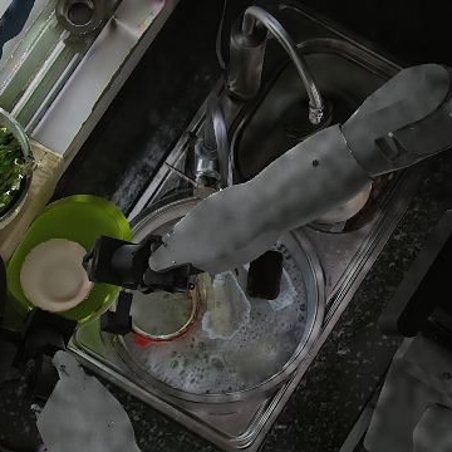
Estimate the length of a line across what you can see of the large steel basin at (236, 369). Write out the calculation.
True size ≈ 32.4 cm
Edges: (140, 379), (324, 286)
Size in the image = sqrt((324 - 140)^2 + (379 - 286)^2) = 206 px
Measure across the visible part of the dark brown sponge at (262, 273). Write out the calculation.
True size ≈ 5.1 cm
Edges: (248, 272), (281, 276)
Size in the image = sqrt((281 - 248)^2 + (276 - 272)^2) = 33 px
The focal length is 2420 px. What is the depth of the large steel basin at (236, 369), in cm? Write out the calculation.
Depth = focal length * true size / size in the image = 2420 * 32.4 / 206 = 380.6 cm
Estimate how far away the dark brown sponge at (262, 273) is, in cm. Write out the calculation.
Depth = focal length * true size / size in the image = 2420 * 5.1 / 33 = 374.0 cm
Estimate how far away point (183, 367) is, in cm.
378.9
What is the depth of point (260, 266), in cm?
382.7
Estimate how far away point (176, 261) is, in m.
3.417
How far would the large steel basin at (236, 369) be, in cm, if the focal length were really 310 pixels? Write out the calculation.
Depth = focal length * true size / size in the image = 310 * 32.4 / 206 = 48.8 cm
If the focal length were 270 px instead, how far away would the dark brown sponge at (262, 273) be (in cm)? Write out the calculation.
Depth = focal length * true size / size in the image = 270 * 5.1 / 33 = 41.7 cm
